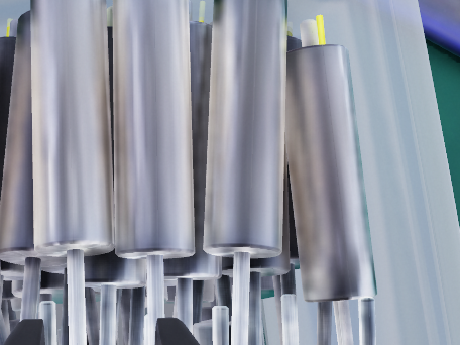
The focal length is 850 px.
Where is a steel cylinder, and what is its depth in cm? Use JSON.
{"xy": [61, 59], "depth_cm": 15.3}
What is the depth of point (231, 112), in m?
0.16
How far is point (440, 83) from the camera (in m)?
0.23
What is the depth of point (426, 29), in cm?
23.1
